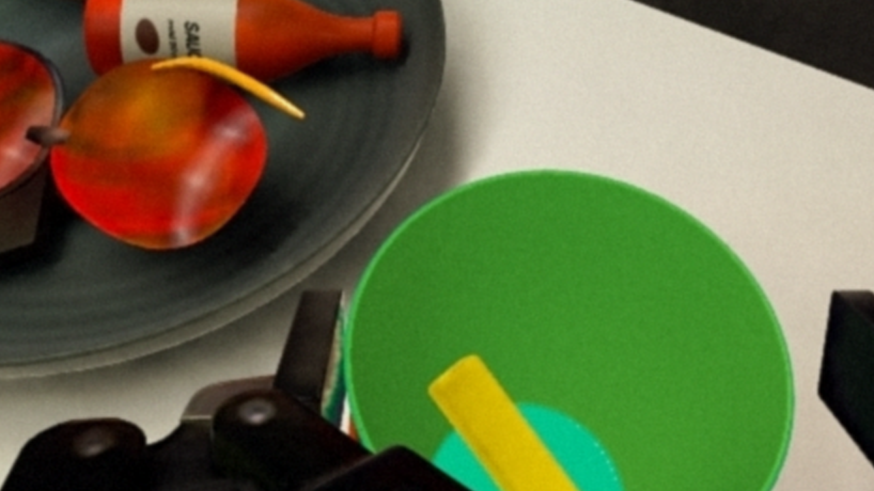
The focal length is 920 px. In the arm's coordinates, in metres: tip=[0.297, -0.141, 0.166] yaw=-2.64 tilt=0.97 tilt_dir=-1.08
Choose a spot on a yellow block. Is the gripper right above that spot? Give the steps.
Yellow block: pixel (512, 456)
Where the gripper would land: (535, 443)
Gap right in the picture ≈ -0.009 m
Gap up in the picture ≈ -0.012 m
Picture right, in the arm's axes = (cos(yaw), sin(yaw)) = (cos(-2.64), sin(-2.64)) = (-0.877, -0.481)
Picture up, in the arm's axes = (-sin(yaw), cos(yaw)) = (0.481, -0.877)
Move = gap right × picture right + gap up × picture up = -0.009 × (-0.877, -0.481) + (-0.012) × (0.481, -0.877) = (0.002, 0.015) m
Goal = tip + move = (0.297, -0.141) + (0.002, 0.015) = (0.299, -0.126) m
Distance to move = √(0.002² + 0.015²) = 0.015 m
Lined up (within 0.02 m)? 0.015 < 0.02, so yes
